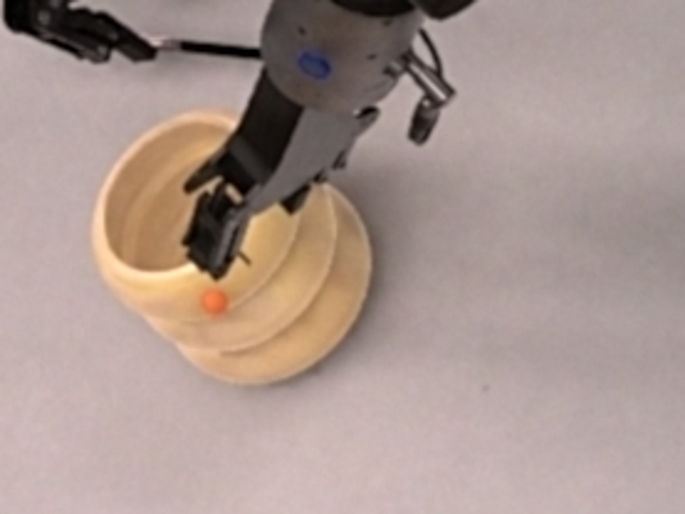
Relative to the camera, point <295, 218> sits at a depth of 2.0 meters.
Comparing point <268, 379> with point <270, 48>, the nearer to the camera is point <270, 48>.
Of point <374, 60> and point <273, 263>, nearest the camera position is point <374, 60>.
The distance from the camera to point <352, 75> is 1.7 meters.
The depth of point <196, 114> is 2.0 meters.
The Euclidean distance from point <295, 218> to point <374, 60> measures 0.3 meters.
